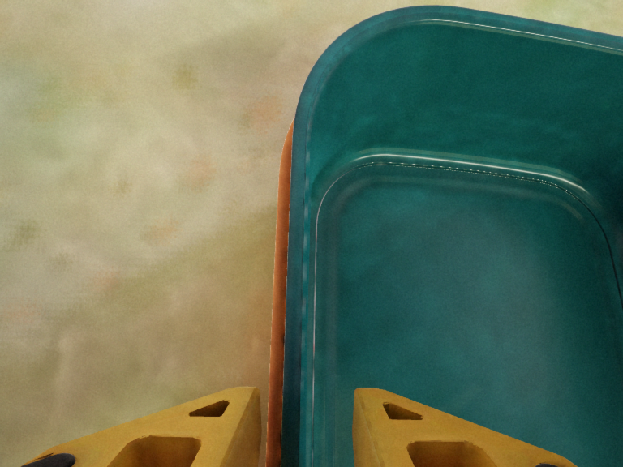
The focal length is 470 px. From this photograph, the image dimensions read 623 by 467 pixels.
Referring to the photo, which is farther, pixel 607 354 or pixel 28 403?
pixel 607 354

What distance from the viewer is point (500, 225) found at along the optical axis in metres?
0.192

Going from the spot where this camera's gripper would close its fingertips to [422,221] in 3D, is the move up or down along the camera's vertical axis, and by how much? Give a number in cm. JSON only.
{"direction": "up", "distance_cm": 3.9}

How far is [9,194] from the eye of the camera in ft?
0.601

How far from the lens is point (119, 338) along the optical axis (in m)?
0.173

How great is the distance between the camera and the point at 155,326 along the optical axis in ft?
0.580

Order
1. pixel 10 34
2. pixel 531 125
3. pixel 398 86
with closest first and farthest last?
pixel 398 86 < pixel 531 125 < pixel 10 34

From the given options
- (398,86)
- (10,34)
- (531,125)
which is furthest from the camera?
(10,34)

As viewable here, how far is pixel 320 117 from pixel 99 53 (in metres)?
0.133

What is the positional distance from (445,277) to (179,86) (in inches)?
5.57

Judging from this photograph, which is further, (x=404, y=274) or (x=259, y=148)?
(x=259, y=148)

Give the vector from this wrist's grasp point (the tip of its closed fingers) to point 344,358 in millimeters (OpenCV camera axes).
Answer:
(11, 8, 68)

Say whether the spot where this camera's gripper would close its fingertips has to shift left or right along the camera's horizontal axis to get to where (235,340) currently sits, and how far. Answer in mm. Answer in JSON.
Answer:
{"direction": "left", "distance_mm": 29}

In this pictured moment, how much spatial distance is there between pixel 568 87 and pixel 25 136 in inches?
8.13

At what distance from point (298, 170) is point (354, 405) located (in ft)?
0.173

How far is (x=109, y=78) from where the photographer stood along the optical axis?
20.7 cm

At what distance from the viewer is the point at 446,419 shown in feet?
0.244

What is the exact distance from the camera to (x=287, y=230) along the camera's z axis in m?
0.127

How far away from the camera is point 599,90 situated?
0.164m

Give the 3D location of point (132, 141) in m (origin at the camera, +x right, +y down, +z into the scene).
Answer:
(-0.075, -0.039, 0.200)

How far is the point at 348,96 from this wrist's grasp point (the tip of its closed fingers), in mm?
94

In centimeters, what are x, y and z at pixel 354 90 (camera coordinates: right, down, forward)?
(1.3, -4.4, 14.6)

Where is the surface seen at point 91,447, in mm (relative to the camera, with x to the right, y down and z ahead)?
(-30, 29, 65)

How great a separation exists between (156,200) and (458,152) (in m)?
0.125

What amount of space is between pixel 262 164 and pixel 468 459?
0.158 meters

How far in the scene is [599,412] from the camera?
174 millimetres

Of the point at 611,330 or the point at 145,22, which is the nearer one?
the point at 611,330
